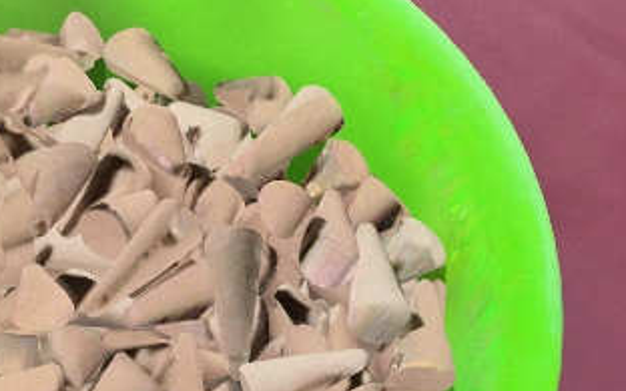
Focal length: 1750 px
Q1. From where this photo was taken, how far away is the loose cone at (235,277)? Reply in plain English.
A1. Approximately 0.472 m.

Q2. Compute the norm of the vector from the loose cone at (235,277) to point (117,135). Reply in plain English.
A2. Straight line: 0.074 m.

Q3. Can you estimate how far point (173,61) is from point (324,121)? Reply in plain English.
A3. About 0.066 m, straight-line.

Q4. Measure how far point (49,59) and point (143,299) are from each other. Reply in plain English.
A4. Straight line: 0.098 m.

Q5. farther from camera: point (500,337) or point (346,195)? Reply in plain English.
A5. Probably point (346,195).

